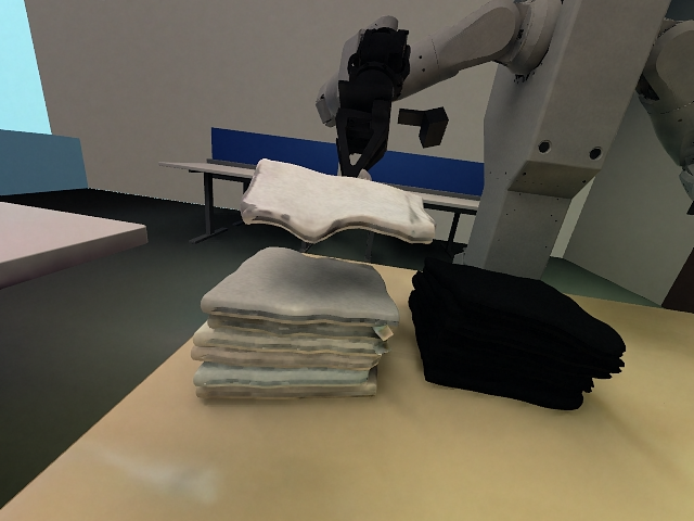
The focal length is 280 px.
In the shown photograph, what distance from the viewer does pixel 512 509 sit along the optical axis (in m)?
0.179

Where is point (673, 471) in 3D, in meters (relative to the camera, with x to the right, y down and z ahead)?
(0.261, 0.168, 0.220)

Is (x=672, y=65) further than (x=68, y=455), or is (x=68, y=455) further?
(x=672, y=65)

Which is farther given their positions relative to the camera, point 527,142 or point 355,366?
point 527,142

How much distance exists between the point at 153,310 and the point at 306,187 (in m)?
1.772

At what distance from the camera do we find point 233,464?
18.4cm

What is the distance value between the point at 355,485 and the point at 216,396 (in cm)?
12.6

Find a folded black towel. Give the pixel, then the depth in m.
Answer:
(539, 306), 0.250 m

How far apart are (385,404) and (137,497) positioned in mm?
179

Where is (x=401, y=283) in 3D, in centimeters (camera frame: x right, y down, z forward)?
(10.2, 4.4, 51.5)

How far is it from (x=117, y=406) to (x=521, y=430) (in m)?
0.330

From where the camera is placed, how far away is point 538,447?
0.738 ft

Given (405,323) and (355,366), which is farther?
(405,323)

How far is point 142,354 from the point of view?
4.151ft

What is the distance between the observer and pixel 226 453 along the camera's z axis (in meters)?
0.190

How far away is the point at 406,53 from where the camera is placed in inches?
15.13

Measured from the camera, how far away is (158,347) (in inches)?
51.89

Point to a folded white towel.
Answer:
[388,207]

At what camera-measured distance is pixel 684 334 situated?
0.463 meters
